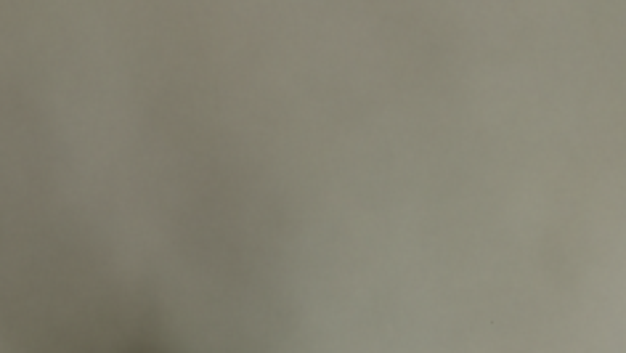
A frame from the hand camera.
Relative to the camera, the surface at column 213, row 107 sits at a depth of 23.2 centimeters.
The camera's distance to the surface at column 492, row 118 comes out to 23.9 centimeters.
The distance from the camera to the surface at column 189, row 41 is 23.4 centimeters.
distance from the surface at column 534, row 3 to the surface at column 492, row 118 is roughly 4.6 centimeters
